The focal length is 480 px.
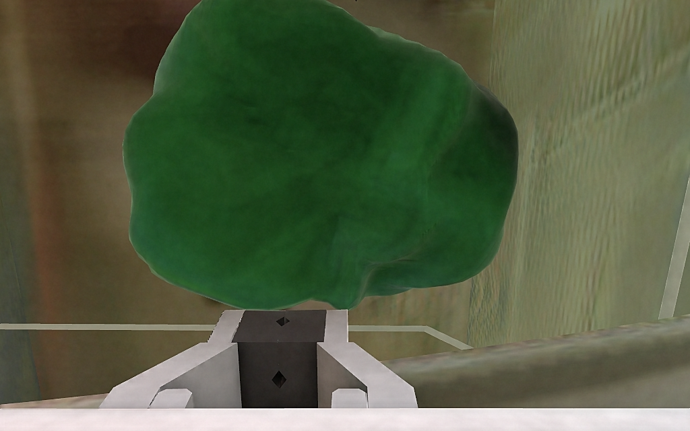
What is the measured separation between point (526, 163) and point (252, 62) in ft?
0.954

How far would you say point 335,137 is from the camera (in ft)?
0.812

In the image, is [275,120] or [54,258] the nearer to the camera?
[275,120]

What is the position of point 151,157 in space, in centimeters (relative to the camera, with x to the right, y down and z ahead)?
(-10.4, -3.1, 25.9)

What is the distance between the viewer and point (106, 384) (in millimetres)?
669

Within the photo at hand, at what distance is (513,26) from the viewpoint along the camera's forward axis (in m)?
0.473

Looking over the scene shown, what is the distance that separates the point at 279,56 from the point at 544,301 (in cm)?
29.3

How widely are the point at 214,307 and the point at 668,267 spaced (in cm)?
52.5

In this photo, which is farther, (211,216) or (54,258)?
(54,258)

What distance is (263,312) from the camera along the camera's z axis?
11.0cm

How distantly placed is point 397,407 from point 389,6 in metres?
0.528

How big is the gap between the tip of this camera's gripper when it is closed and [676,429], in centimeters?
8.0

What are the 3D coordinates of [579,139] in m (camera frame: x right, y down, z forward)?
(0.165, -0.054, 0.338)

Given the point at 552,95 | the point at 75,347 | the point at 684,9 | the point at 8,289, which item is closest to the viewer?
the point at 684,9

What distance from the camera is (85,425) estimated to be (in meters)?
0.061

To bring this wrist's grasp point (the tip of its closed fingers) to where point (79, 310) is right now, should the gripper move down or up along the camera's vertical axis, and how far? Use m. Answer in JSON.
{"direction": "down", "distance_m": 0.097}

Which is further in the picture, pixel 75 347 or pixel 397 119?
pixel 75 347

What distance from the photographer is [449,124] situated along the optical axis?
0.726 ft

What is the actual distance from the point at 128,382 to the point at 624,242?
0.934ft

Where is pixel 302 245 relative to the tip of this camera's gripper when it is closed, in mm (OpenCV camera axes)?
(-10, -13, 144)

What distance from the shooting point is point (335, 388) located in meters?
0.092

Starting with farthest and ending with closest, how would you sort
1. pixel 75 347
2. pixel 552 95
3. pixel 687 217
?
pixel 75 347 > pixel 552 95 > pixel 687 217

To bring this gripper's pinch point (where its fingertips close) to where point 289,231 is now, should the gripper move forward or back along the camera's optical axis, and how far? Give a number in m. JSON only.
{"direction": "forward", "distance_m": 0.138}

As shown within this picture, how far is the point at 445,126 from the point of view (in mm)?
222

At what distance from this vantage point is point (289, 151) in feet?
0.821

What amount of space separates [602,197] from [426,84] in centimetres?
15.6

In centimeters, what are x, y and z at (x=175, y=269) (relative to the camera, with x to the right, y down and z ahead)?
(-9.1, 2.9, 25.7)
